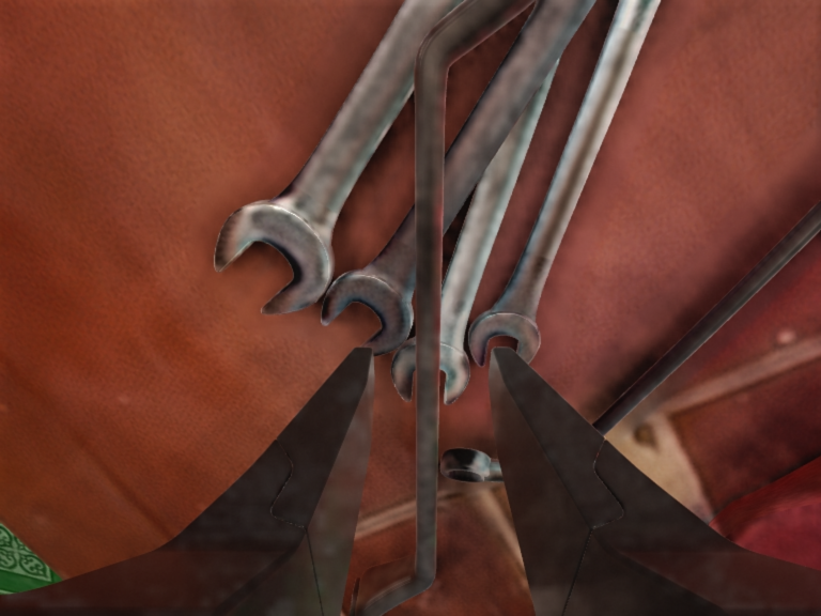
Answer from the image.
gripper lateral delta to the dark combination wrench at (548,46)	right by 1 inch
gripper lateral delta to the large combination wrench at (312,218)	left by 1 inch
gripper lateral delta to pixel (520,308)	right by 1 inch
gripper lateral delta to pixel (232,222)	left by 2 inches
